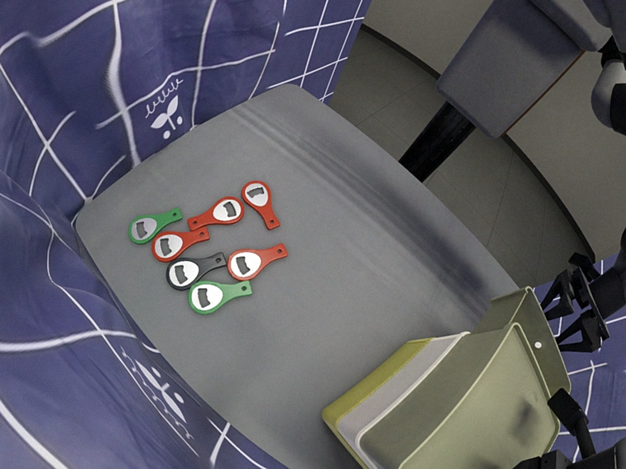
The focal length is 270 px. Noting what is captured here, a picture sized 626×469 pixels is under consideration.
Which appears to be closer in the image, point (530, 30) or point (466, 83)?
point (530, 30)

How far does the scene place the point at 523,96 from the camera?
33.3 cm

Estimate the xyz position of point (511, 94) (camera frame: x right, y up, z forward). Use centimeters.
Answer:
(35.7, 25.1, 34.6)

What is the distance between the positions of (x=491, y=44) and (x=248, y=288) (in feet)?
1.880

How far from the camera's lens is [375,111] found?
1.805 m

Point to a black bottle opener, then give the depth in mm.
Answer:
[197,272], 367 mm

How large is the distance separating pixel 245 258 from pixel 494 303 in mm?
365

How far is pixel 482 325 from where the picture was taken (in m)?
0.277

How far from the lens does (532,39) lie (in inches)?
9.98

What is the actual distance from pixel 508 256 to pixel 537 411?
1.826m

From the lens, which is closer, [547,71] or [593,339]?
[593,339]

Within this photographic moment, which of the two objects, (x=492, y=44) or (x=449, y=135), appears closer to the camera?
(x=492, y=44)

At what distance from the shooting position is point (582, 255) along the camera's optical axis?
10.50 inches

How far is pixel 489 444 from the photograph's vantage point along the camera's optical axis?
0.542 ft

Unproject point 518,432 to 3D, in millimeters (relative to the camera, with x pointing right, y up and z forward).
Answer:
(223, -214, 175)

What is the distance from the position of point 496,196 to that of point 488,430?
85.57 inches

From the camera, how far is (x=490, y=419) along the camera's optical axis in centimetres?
17.7

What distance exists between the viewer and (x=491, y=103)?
388 millimetres

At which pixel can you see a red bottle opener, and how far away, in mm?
(181,243), 377 mm

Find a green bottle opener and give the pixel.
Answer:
[218, 295]
